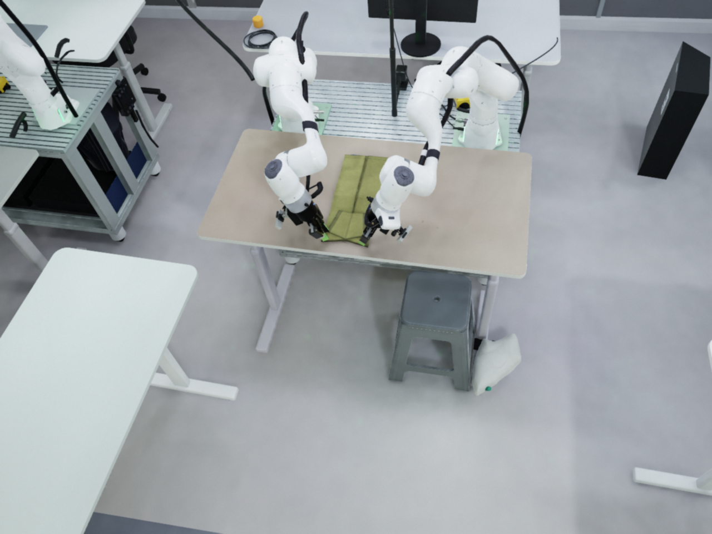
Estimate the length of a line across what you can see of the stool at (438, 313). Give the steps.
Real span ≈ 46.5 cm
Edges: (430, 373), (445, 273)
Span in pixels = √((445 - 430)² + (373 - 273)²) = 101 px
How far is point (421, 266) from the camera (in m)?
2.059
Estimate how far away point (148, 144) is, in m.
3.480
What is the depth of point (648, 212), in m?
3.229
